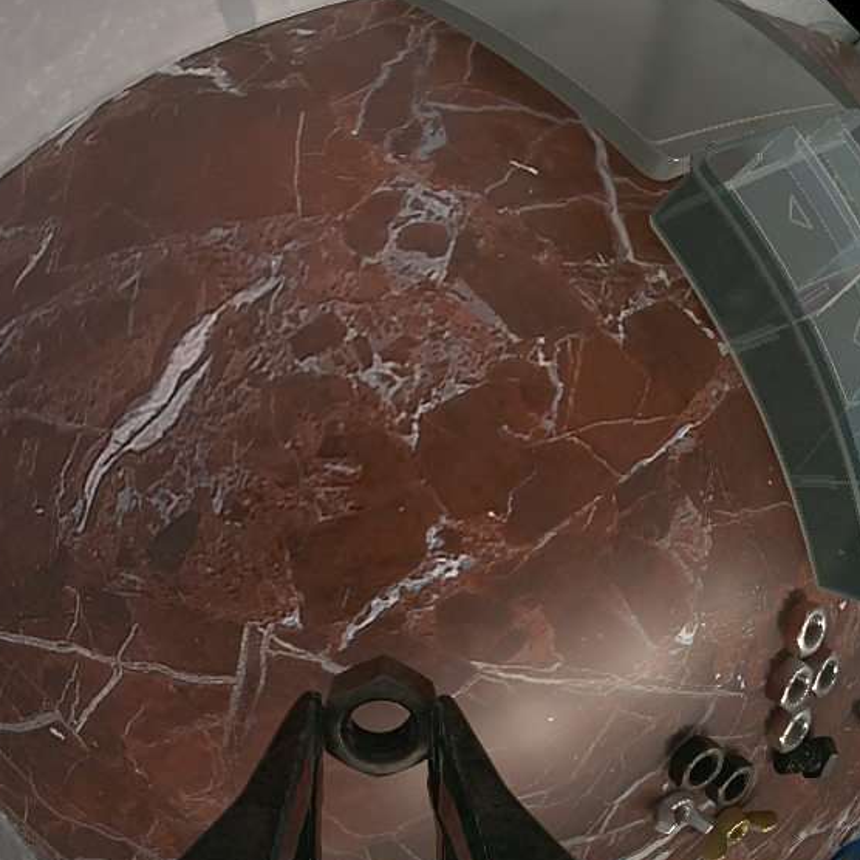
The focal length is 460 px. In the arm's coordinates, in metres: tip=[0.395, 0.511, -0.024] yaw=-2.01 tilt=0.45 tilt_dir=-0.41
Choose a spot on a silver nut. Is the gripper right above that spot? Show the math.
Silver nut: at (822, 684)
Where the gripper would land: (382, 633)
Offset right in the picture ≈ 0.230 m
Offset up in the picture ≈ -0.052 m
Picture right, in the arm's axes = (cos(yaw), sin(yaw)) = (cos(-2.01), sin(-2.01)) = (-0.425, -0.905)
Picture up, in the arm's axes = (-sin(yaw), cos(yaw)) = (0.905, -0.425)
Move = offset right × picture right + offset up × picture up = 0.230 × (-0.425, -0.905) + (-0.052) × (0.905, -0.425) = (-0.145, -0.186) m
Goal = tip + move = (0.395, 0.511) + (-0.145, -0.186) = (0.250, 0.325) m
Distance to move = √((-0.145)² + (-0.186)²) = 0.236 m
Lined up (within 0.02 m)? 0.236 ≥ 0.02, so no
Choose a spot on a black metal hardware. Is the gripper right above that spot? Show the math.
Black metal hardware: at (709, 752)
Where the gripper would land: (382, 633)
Offset right in the picture ≈ 0.141 m
Offset up in the picture ≈ -0.063 m
Picture right, in the arm's axes = (cos(yaw), sin(yaw)) = (cos(-2.01), sin(-2.01)) = (-0.425, -0.905)
Picture up, in the arm's axes = (-sin(yaw), cos(yaw)) = (0.905, -0.425)
Move = offset right × picture right + offset up × picture up = 0.141 × (-0.425, -0.905) + (-0.063) × (0.905, -0.425) = (-0.117, -0.101) m
Goal = tip + move = (0.395, 0.511) + (-0.117, -0.101) = (0.278, 0.410) m
Distance to move = √((-0.117)² + (-0.101)²) = 0.155 m
Lined up (within 0.02 m)? 0.155 ≥ 0.02, so no
